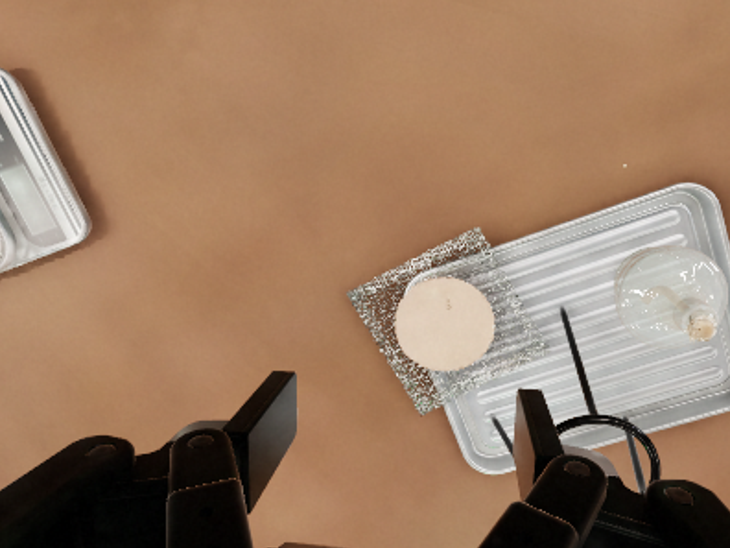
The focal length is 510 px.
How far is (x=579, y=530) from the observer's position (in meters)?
0.087

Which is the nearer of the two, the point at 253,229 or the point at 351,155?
the point at 351,155

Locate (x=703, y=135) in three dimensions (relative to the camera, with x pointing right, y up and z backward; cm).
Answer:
(25.9, 10.5, -35.5)

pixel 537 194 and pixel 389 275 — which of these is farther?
pixel 389 275

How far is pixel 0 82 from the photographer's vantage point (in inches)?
16.87

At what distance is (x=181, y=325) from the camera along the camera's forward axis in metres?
0.485

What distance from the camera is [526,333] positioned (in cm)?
42.2

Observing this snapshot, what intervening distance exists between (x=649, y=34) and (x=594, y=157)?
9.5 centimetres

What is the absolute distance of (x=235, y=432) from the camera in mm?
123

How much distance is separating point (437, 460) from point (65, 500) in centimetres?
41.5

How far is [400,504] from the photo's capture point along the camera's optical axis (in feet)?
1.626

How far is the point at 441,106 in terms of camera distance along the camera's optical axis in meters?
0.388

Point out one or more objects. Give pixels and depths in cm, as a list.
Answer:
- alcohol lamp [688,312]: 30.3 cm
- black tripod [657,473]: 29.9 cm
- digital scale [24,214]: 45.1 cm

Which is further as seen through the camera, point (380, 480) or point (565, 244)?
point (380, 480)

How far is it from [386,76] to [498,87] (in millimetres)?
87

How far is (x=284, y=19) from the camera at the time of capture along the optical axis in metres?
0.393

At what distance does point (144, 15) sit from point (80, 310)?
26.3 cm

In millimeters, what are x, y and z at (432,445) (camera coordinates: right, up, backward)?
(65, -158, -472)
